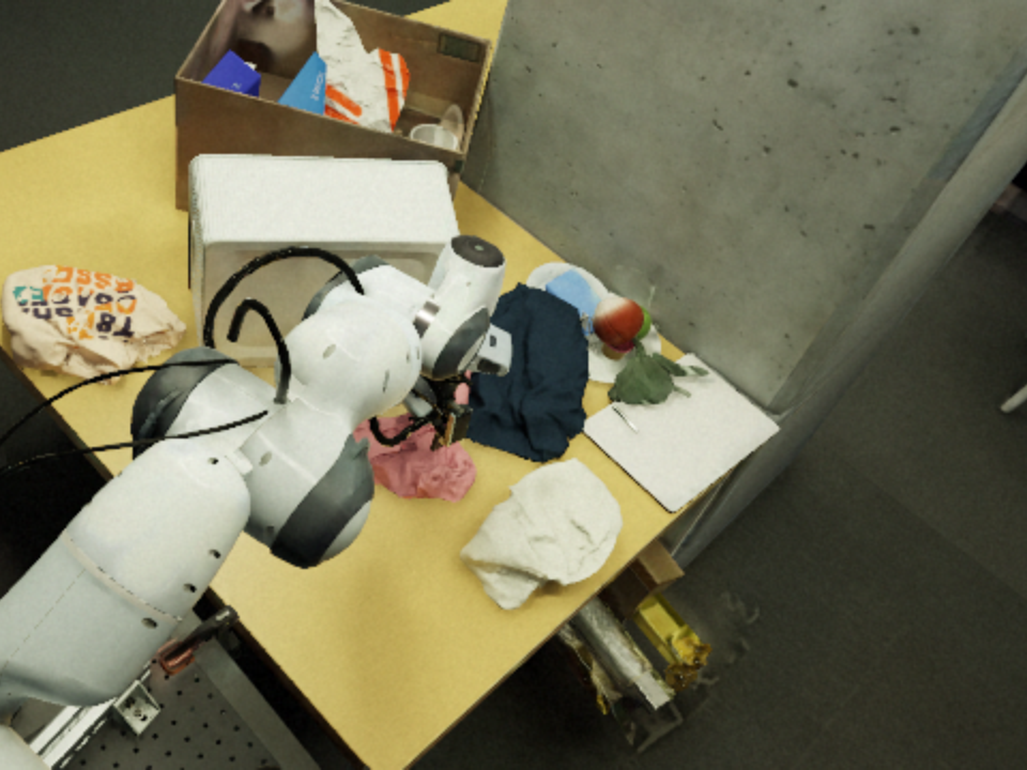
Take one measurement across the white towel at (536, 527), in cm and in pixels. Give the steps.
Actual span ≈ 15.4 cm
Opposite edges: (509, 490), (577, 581)
Span in pixels = √((577 − 509)² + (581 − 490)²) = 114 px
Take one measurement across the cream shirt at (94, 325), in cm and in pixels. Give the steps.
Actual span ≈ 25.7 cm
Opposite edges: (0, 307), (177, 342)
Span in pixels = √((177 − 0)² + (342 − 307)²) = 180 px
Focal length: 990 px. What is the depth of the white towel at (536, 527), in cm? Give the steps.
Depth = focal length × actual span / span in pixels = 990 × 15.4 / 114 = 133.7 cm
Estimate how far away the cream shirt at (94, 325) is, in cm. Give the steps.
Depth = focal length × actual span / span in pixels = 990 × 25.7 / 180 = 141.3 cm
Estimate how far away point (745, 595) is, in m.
2.320
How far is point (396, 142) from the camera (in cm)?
155.9
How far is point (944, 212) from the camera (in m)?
1.497
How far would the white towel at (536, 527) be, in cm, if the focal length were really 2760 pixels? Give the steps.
Depth = focal length × actual span / span in pixels = 2760 × 15.4 / 114 = 372.8 cm
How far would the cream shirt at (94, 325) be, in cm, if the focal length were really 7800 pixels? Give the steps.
Depth = focal length × actual span / span in pixels = 7800 × 25.7 / 180 = 1113.7 cm
